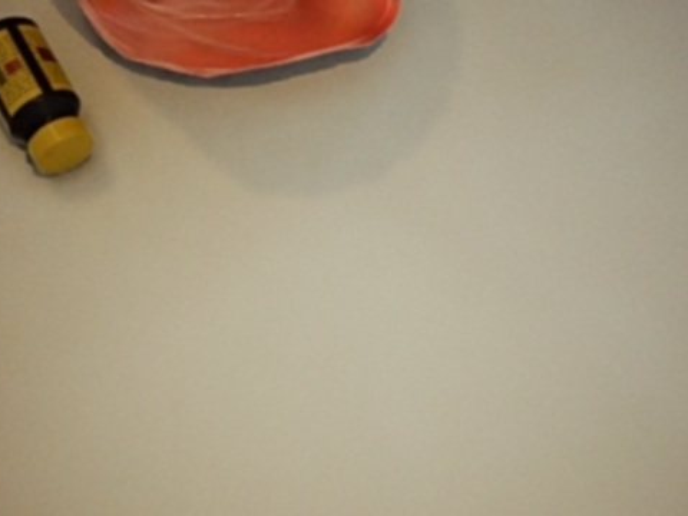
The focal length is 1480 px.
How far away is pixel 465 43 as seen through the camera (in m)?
1.093

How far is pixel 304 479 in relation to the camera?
0.934 m

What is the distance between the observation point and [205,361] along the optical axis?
962mm

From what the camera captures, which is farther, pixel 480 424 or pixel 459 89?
pixel 459 89

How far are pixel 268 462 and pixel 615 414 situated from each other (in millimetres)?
231

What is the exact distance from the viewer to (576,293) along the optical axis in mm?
1012

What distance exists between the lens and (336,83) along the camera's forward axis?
106.5cm

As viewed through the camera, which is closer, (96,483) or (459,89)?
(96,483)

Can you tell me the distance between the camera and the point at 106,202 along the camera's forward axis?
1004 millimetres

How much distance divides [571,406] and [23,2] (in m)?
0.482

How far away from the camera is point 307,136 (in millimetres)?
1044

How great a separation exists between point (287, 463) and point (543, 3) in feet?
1.355

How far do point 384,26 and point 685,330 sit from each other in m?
0.293

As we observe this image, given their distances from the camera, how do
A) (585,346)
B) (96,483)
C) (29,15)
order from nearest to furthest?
(96,483) → (585,346) → (29,15)

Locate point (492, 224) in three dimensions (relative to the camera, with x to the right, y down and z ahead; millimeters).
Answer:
(103, -23, 1029)

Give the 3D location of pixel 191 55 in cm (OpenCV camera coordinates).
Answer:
(-10.3, -13.7, 99.7)

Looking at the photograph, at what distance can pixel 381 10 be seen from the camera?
3.322ft
